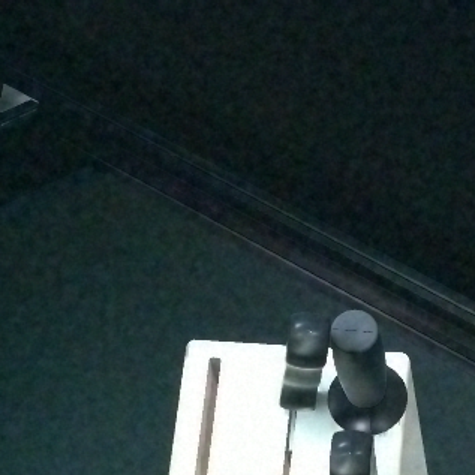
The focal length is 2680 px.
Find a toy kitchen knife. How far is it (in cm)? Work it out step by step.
Location: (301, 340)
Endpoints: (280, 386), (317, 392)
Apparent span = sqrt((317 - 280)^2 + (392 - 386)^2) = 37 px
True span ≈ 1.2 cm
Depth = focal length * true span / apparent span = 2680 * 1.2 / 37 = 86.9 cm
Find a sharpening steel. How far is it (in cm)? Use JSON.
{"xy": [357, 343], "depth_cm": 79.7}
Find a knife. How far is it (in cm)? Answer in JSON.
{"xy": [361, 466], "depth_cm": 78.0}
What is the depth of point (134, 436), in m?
1.05
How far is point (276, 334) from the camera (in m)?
1.11
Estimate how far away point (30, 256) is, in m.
1.16
